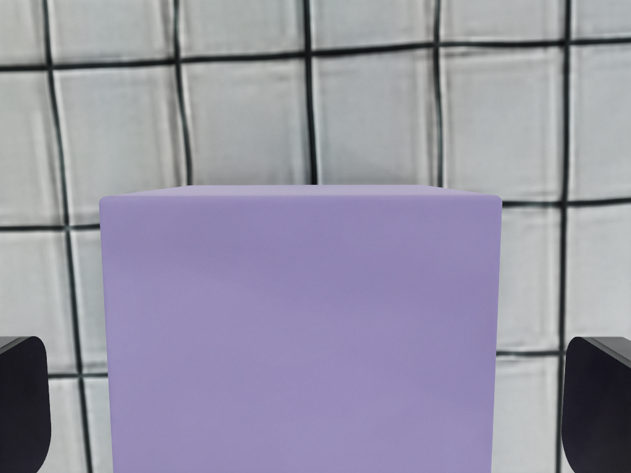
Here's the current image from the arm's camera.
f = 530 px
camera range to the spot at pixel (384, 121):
15.6 centimetres
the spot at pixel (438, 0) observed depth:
15.2 centimetres
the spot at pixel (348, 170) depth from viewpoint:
15.8 centimetres
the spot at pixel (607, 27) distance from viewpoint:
15.3 centimetres
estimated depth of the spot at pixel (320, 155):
15.7 centimetres
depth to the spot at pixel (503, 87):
15.5 centimetres
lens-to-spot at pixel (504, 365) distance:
16.5 centimetres
